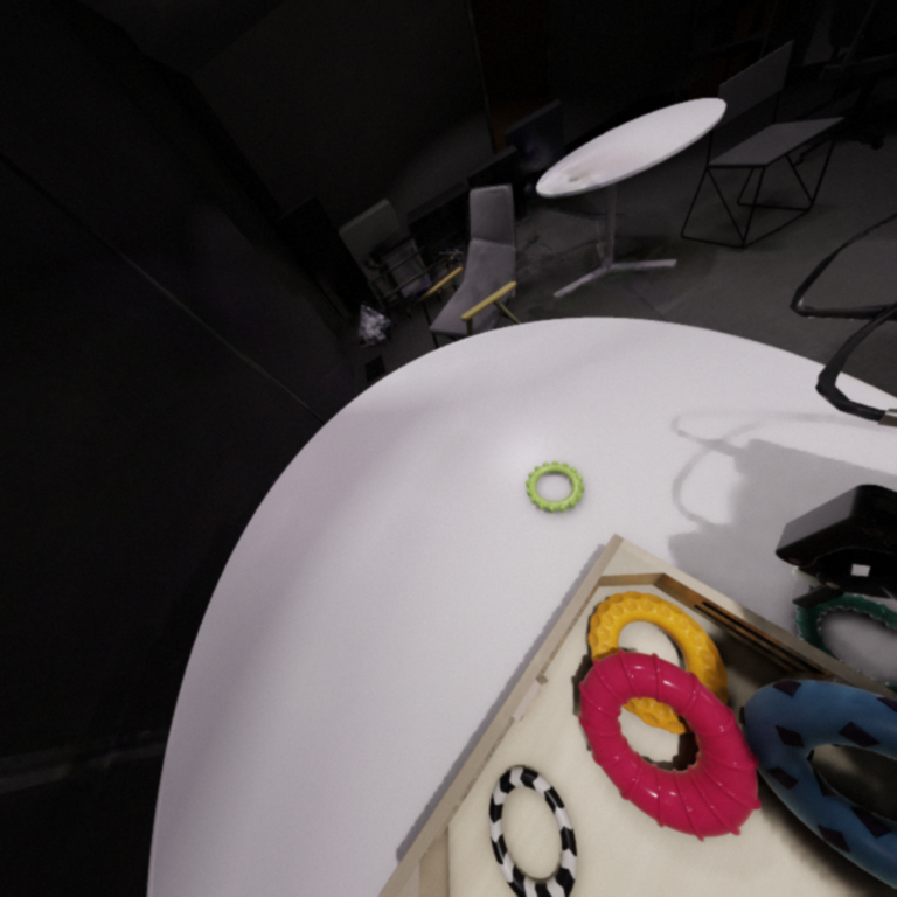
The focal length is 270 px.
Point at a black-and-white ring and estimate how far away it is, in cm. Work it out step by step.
Pixel: (568, 864)
Endpoints: (489, 832), (573, 832)
Size in the image = 573 - 489 = 84 px
Real size ≈ 5.9 cm
Depth = focal length × real size / size in the image = 270 × 5.9 / 84 = 19.0 cm
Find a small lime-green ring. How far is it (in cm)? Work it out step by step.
Pixel: (533, 493)
Endpoints: (552, 461), (557, 510)
Size in the image = √((557 - 552)² + (510 - 461)²) = 49 px
Real size ≈ 6.3 cm
Depth = focal length × real size / size in the image = 270 × 6.3 / 49 = 34.7 cm
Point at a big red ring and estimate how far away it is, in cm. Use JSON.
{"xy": [713, 802], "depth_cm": 15.6}
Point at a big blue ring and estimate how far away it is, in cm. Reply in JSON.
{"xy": [792, 714], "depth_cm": 14.8}
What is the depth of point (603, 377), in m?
0.403
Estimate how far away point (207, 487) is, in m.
0.974
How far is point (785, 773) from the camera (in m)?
0.151
